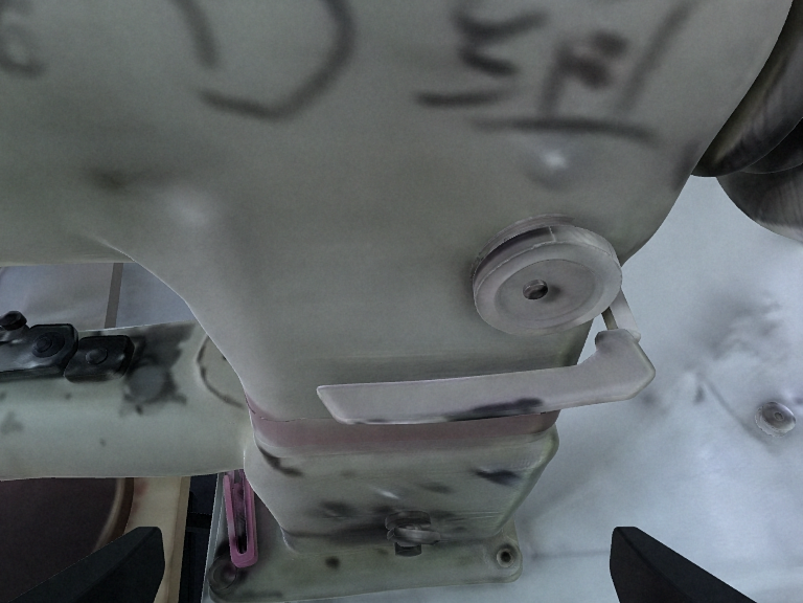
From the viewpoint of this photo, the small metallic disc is 43.4 cm away.
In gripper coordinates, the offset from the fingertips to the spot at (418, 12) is 0.6 cm right, 10.4 cm up and 2.9 cm forward.
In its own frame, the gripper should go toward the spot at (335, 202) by 1.5 cm left and 6.4 cm up.
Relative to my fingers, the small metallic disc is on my right.
